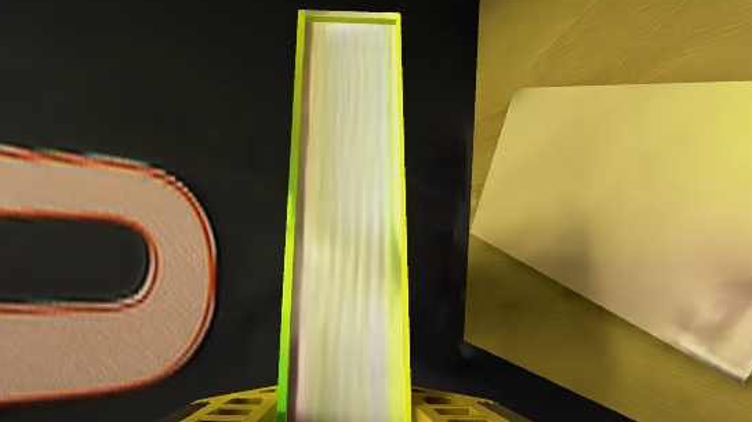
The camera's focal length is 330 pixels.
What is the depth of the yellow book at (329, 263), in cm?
10.3
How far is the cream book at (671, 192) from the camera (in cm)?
23.9
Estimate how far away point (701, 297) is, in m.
0.222
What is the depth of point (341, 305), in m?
0.104
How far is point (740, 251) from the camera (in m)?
0.206
